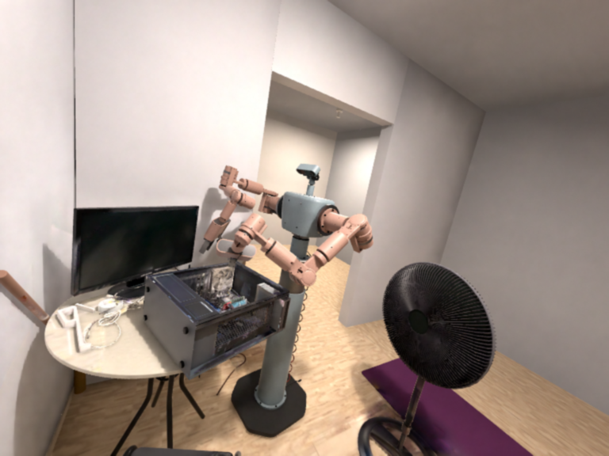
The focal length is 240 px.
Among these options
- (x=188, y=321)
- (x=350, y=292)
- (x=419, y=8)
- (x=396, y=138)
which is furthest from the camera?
(x=350, y=292)

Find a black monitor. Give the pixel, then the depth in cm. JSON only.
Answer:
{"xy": [148, 244], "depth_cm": 113.2}

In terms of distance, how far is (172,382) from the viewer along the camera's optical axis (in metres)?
1.115

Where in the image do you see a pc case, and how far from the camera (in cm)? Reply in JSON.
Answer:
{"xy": [188, 337], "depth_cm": 73.2}

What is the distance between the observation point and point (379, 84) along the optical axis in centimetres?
197.4

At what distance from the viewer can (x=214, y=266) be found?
116.2 cm

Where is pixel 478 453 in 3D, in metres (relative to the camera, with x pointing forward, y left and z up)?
(1.465, -1.078, -1.397)

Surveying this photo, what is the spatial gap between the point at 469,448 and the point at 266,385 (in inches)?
52.48

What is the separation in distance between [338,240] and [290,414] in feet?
4.041

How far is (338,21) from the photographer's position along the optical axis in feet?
5.460

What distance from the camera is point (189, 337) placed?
2.381ft

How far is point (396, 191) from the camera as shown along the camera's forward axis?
240.9 centimetres

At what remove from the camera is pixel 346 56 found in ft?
5.777

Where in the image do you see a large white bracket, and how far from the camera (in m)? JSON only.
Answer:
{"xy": [85, 347], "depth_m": 0.761}

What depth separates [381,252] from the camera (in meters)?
2.533

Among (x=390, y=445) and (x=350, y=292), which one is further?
(x=350, y=292)

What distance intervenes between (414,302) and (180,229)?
1.265 metres

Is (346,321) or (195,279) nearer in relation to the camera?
(195,279)

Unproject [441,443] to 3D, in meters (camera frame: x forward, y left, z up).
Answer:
(1.481, -0.857, -1.353)

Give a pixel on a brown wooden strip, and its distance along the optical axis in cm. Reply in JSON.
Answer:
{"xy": [10, 281], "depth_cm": 67.4}

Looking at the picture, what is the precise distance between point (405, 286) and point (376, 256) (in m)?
1.326
